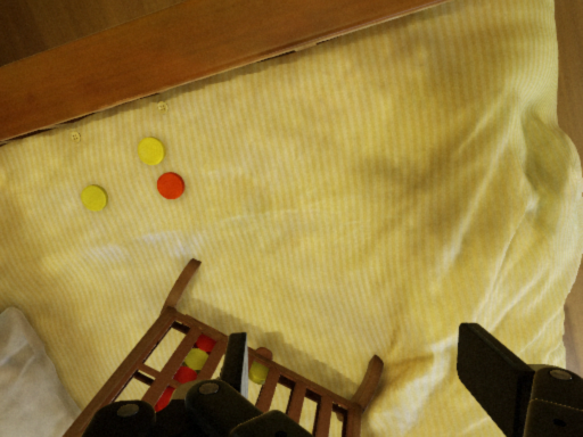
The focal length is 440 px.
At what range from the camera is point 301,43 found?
352mm

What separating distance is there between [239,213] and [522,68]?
1.073 ft

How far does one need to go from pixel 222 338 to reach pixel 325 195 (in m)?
0.21

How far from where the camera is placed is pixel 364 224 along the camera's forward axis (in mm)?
475

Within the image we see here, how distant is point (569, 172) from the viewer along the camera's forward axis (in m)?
0.49

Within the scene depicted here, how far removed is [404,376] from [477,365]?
14.72 inches

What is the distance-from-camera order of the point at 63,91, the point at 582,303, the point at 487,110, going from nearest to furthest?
the point at 63,91 < the point at 487,110 < the point at 582,303

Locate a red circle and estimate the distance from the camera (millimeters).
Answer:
(171,184), 508 millimeters

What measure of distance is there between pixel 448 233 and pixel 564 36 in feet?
3.21

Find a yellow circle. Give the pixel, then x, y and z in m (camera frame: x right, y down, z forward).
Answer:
[149,155], at (-0.162, -0.072, 0.501)

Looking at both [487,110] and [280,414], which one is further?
[487,110]

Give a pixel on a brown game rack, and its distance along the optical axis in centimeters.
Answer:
(137, 359), 44.2 centimeters

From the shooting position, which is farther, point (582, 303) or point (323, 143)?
point (582, 303)

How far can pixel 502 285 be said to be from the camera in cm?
46.6

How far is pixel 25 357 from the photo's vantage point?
0.60 meters

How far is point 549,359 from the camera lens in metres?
0.53

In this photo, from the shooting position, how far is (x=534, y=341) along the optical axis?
0.51 meters

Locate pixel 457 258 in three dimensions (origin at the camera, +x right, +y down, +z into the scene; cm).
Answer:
(16.9, 4.1, 44.9)

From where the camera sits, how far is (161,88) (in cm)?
38.2

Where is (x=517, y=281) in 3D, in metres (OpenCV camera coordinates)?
(0.242, 0.068, 0.470)
